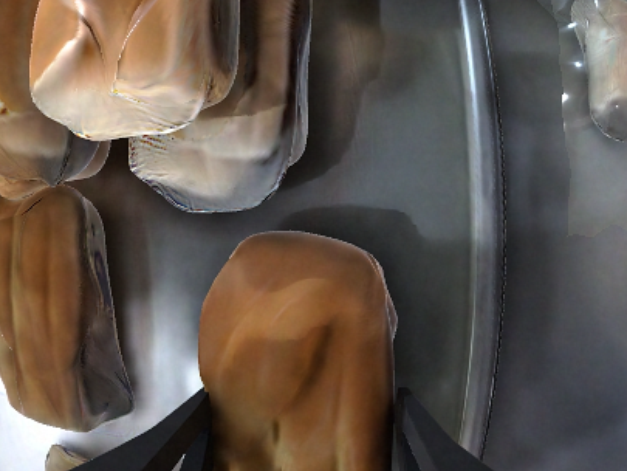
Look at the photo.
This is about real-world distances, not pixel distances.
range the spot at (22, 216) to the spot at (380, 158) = 15.4 centimeters
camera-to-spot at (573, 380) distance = 13.4 centimeters
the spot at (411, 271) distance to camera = 13.8 centimeters
